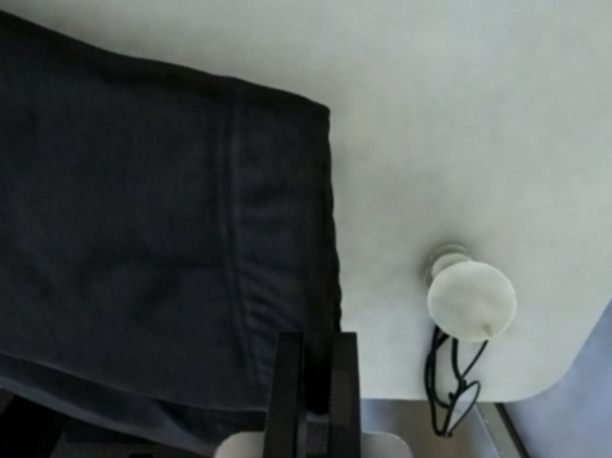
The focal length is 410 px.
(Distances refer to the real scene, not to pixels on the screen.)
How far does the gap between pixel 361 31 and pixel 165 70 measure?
110 millimetres

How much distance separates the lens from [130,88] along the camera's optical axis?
0.436 feet

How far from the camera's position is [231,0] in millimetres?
188

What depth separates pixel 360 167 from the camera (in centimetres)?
23.3

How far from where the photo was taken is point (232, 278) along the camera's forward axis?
5.82 inches

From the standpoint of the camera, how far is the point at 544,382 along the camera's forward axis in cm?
33.7

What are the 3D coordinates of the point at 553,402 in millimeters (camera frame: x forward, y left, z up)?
(597, -368, -256)

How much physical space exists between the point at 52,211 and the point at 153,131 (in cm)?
7.0

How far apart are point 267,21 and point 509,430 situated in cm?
74.2

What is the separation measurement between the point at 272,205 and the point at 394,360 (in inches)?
9.12

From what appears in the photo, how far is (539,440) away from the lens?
62.1cm

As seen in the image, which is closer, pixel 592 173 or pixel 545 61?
pixel 545 61

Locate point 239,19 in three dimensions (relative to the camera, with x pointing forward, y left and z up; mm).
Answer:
(192, 31, 99)

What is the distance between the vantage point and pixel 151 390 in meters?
0.203

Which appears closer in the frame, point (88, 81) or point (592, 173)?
point (88, 81)

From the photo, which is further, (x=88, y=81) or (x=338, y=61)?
(x=338, y=61)

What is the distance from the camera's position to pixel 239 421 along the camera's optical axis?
18.7cm
